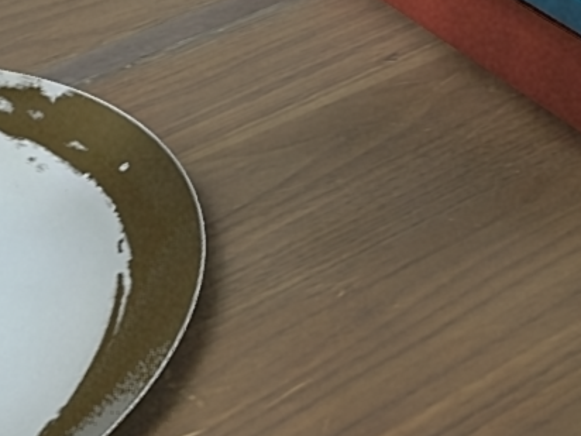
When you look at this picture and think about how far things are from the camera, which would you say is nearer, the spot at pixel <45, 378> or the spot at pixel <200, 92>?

The spot at pixel <45, 378>

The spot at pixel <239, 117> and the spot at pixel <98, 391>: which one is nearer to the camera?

The spot at pixel <98, 391>

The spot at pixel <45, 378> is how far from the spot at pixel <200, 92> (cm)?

15.8 cm

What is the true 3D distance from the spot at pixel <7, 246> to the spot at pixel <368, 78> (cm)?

14.8 cm

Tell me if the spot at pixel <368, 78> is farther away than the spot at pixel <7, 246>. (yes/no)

Yes

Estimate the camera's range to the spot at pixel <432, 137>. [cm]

51.6 cm

